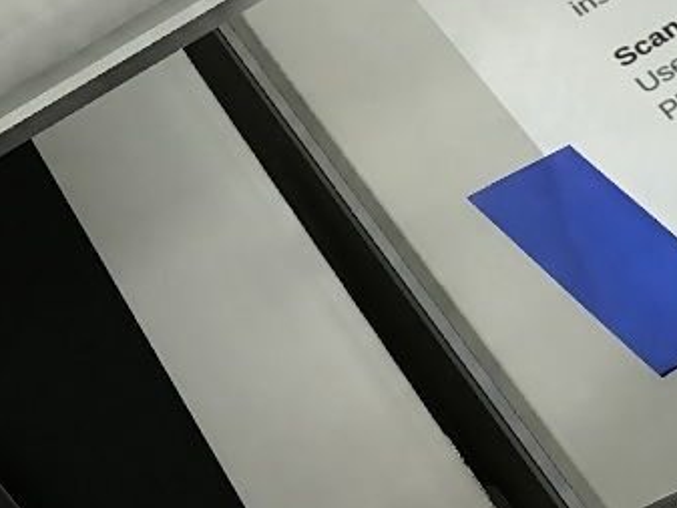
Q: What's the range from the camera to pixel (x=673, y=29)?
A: About 375 millimetres.
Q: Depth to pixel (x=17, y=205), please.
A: About 372 millimetres.
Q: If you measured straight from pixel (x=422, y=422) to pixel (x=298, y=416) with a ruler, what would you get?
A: About 24 millimetres.
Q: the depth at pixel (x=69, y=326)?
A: About 353 millimetres.
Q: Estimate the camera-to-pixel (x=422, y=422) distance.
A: About 324 millimetres.
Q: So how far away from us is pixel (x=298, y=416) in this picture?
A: About 331 millimetres.
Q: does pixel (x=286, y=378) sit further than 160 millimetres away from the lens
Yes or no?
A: Yes.
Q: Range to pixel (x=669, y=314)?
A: About 339 millimetres.
